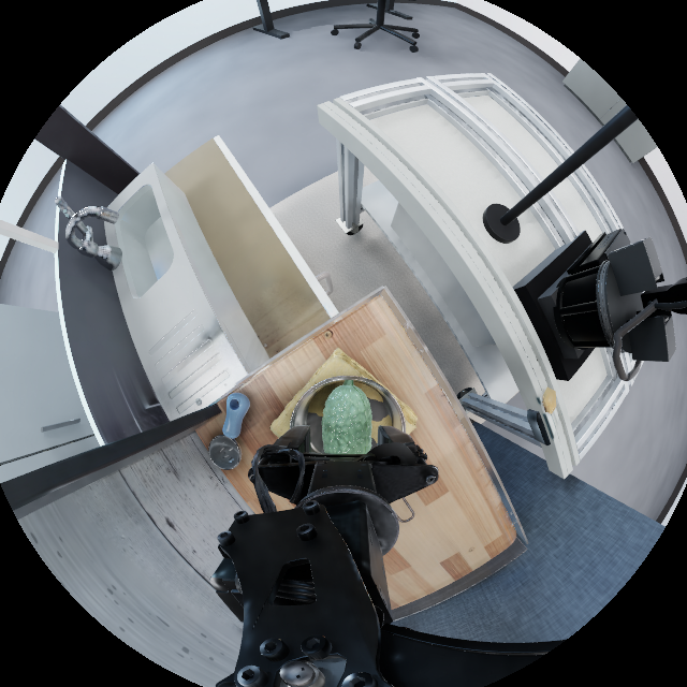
**Say how far the tool tip is from the grey scoop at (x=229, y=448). Tell me briefly.**
That's about 13.6 centimeters.

**what's the forward distance to the green bumpy vegetable from the fingertips along the gripper's axis
Tell me briefly.**
0.7 centimeters more.

**how far ahead of the gripper tips is the surface at (x=389, y=128) along its axis
Tell me briefly.**
It's 10.0 centimeters.

**Where's the surface at (x=555, y=235) relative to you, gripper frame, all three ways? Reply in plain English.**
32.9 centimeters to the right, 24.2 centimeters up and 8.5 centimeters forward in the hand's frame.

